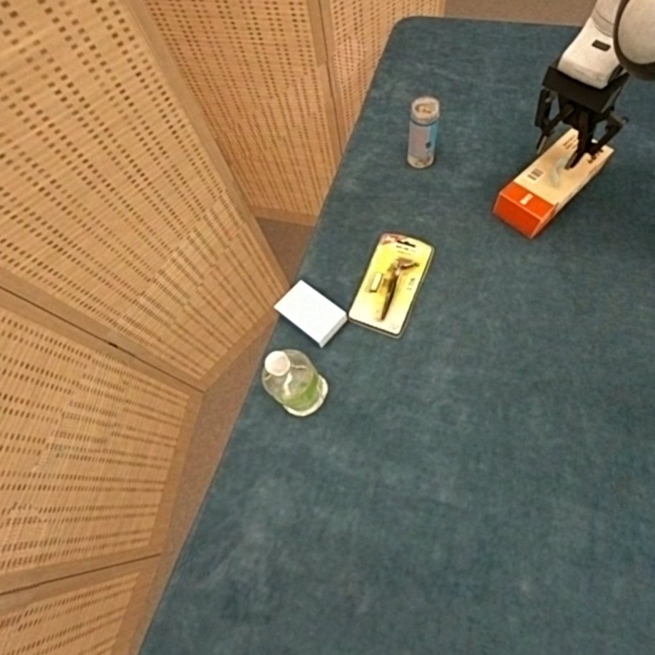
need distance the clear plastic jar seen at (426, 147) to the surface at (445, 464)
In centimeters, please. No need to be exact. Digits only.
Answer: 57
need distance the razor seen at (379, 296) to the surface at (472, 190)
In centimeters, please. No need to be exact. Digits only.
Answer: 30
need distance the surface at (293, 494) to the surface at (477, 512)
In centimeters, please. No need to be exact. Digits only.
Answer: 25
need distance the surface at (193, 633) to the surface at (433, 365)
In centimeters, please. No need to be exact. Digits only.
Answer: 46
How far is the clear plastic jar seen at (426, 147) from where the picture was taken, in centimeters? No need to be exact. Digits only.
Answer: 65
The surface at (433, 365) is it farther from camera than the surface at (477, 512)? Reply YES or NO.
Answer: YES.
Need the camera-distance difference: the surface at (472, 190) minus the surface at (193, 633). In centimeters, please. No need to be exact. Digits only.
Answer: 20
